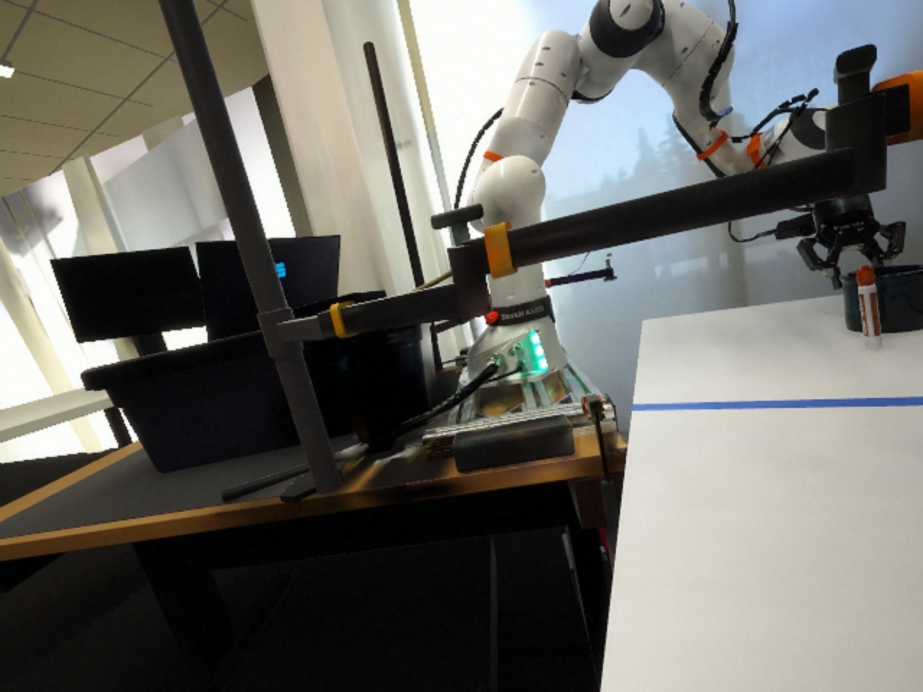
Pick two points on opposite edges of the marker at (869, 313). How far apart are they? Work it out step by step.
True size ≈ 9.1 cm
Opposite edges: (866, 285), (873, 347)
Apparent size = √((873 - 866)² + (347 - 285)²) = 62 px
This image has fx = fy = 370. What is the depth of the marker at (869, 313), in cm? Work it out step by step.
Depth = focal length · true size / apparent size = 370 · 9.1 / 62 = 54.3 cm
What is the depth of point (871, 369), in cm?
48.1
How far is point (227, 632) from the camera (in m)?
1.023
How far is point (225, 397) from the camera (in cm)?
68.5
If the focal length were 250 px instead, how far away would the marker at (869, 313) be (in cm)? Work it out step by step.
Depth = focal length · true size / apparent size = 250 · 9.1 / 62 = 36.7 cm
